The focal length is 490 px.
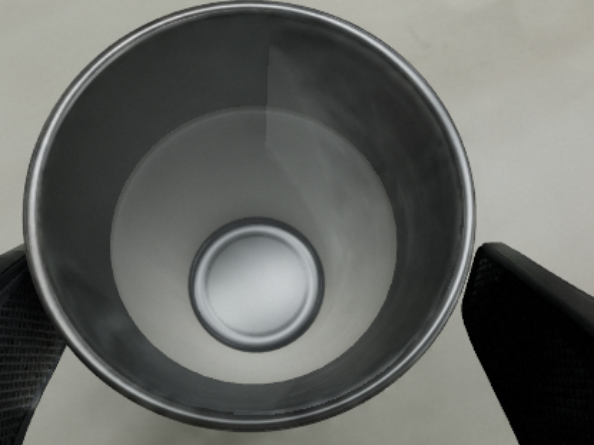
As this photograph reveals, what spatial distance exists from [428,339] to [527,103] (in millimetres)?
201

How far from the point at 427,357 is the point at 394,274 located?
0.324ft

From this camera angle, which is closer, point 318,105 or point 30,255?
point 30,255

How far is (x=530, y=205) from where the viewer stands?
0.768 ft

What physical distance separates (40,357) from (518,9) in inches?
10.82

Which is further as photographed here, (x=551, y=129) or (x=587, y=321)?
(x=551, y=129)

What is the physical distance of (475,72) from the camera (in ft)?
0.825

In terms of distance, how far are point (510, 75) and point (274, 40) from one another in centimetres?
18.1

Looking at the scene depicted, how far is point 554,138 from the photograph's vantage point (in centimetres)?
24.5

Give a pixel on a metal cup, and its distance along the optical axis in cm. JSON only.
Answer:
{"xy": [305, 159], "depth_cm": 13.6}

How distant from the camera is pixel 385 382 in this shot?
86 millimetres

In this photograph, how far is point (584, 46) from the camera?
26.1 cm

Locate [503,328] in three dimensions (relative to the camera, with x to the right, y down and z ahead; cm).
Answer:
(4.5, 2.4, 10.9)

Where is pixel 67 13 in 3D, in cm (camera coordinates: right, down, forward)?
(-11.6, -10.5, 24.4)

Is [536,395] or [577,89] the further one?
[577,89]

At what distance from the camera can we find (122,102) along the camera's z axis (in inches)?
4.40

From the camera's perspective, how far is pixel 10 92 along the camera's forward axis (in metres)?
0.230

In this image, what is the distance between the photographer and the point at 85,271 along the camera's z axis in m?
0.106
